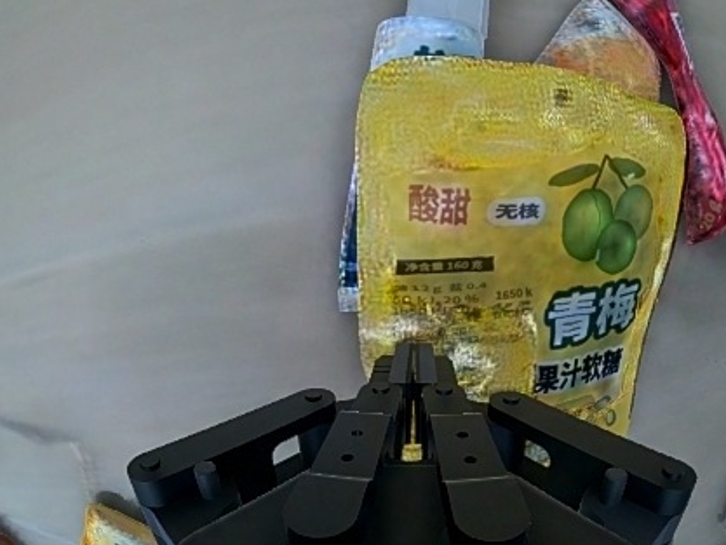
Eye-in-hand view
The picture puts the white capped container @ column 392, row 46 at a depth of 0.151 m.
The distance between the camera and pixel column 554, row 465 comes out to 0.085 m.
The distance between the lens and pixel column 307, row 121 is 0.186 m.
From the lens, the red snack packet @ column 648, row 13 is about 0.153 m away.
